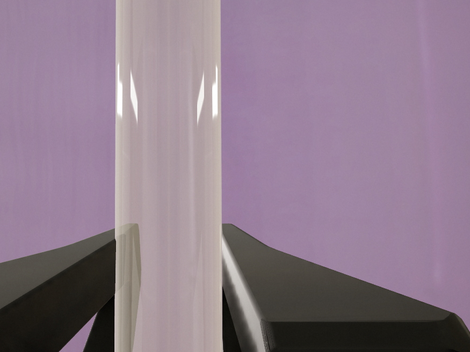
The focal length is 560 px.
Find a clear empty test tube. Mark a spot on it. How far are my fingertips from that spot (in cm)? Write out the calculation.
Where the fingertips would meet: pixel (180, 250), depth: about 12.6 cm
Clear empty test tube: pixel (175, 237), depth: about 9.2 cm
Ahead = object depth - fingertip depth = 9.2 - 12.6 = -3.4 cm
Right of the fingertips: about 0.2 cm
Down from the fingertips: about -0.9 cm
Distance = sqrt(ahead^2 + right^2 + down^2) = sqrt((-3.4)^2 + 0.2^2 + (-0.9)^2) = 3.5 cm
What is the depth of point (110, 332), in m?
0.107
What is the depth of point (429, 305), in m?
0.054
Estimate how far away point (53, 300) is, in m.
0.066
